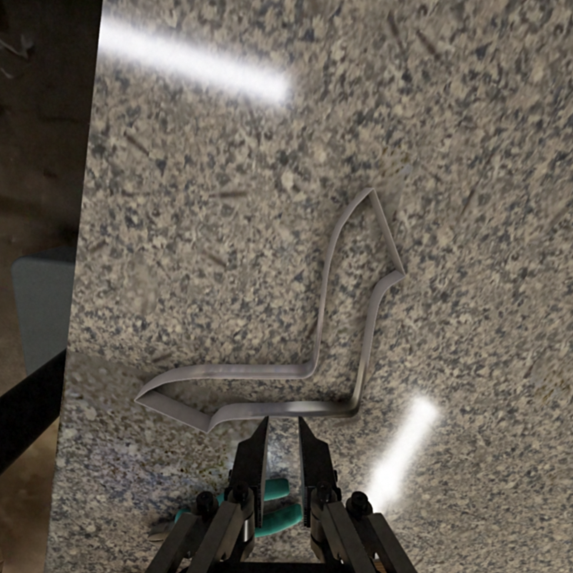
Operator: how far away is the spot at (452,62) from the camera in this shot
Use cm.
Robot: Roughly 19 centimetres
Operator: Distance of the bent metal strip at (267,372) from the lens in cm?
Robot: Roughly 25 centimetres
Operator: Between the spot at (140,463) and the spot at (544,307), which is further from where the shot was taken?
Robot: The spot at (140,463)
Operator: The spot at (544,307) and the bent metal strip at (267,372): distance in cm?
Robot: Roughly 24 centimetres
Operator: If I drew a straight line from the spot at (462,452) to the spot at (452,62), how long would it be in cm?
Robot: Roughly 34 centimetres
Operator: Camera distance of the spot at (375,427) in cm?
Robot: Roughly 28 centimetres
